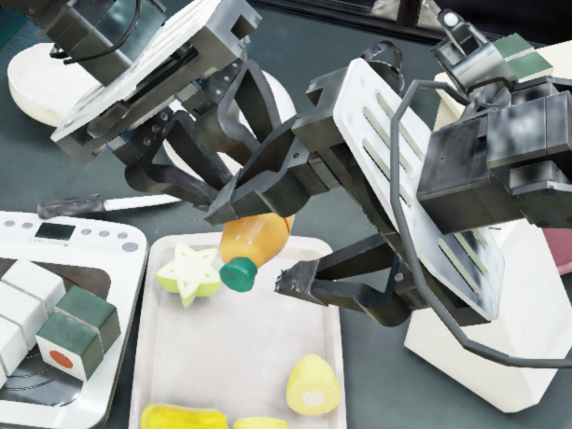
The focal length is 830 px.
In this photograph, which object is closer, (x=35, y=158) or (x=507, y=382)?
(x=507, y=382)

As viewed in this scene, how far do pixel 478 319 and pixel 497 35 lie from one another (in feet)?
1.644

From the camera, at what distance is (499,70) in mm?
415

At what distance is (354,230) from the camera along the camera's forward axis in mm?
707

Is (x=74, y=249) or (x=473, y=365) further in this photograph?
(x=74, y=249)

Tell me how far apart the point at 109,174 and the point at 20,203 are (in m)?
0.080

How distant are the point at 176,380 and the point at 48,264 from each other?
132 mm

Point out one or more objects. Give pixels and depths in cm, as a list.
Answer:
- yellow toy food [305,393]: 58.1 cm
- sushi slice [78,356]: 54.2 cm

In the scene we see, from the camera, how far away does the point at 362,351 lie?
63.5 cm

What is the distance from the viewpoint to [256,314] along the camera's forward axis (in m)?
0.647

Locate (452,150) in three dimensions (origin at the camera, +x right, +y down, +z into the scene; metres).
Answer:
(0.077, -0.030, 0.387)

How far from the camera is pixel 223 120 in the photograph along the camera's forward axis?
1.359 ft

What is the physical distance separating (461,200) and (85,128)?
0.229 metres

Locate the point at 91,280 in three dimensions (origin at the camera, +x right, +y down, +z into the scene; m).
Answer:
(-0.145, 0.049, 0.621)

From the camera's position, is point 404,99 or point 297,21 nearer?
point 404,99

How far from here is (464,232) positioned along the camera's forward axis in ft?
1.364

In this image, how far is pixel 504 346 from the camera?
0.557 m

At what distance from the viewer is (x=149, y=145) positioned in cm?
46.6
